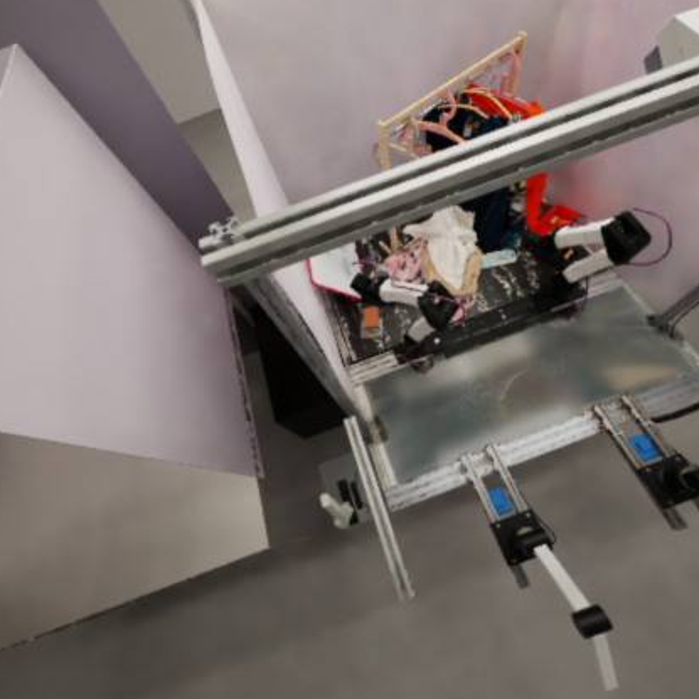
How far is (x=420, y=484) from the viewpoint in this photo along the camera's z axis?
3.593ft

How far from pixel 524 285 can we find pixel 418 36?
0.96 m

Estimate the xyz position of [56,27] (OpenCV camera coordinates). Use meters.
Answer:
(-0.744, -0.814, 0.931)

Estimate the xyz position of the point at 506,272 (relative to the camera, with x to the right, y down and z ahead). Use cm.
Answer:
(70.2, -32.3, 140.1)

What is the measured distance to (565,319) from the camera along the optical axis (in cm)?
124.8

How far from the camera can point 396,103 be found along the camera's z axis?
129.0 centimetres

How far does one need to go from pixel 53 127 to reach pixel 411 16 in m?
1.10

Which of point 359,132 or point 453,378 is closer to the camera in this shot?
point 453,378

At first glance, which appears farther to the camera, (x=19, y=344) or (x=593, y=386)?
(x=593, y=386)

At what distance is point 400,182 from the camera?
1.144 feet

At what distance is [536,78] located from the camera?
1373 millimetres

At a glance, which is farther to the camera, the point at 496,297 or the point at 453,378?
the point at 496,297

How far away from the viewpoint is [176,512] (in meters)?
1.22

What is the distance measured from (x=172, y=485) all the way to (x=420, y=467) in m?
0.97

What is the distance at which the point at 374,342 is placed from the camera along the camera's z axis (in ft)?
4.52

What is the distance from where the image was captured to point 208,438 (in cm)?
101.8

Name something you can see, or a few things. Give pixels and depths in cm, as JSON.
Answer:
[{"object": "tan cloth", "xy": [472, 275], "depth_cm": 138.5}, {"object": "wooden clothes rack", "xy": [519, 53], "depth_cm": 113.4}, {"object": "white cloth", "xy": [450, 229], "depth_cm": 139.1}]

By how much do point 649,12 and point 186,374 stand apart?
5.505 feet
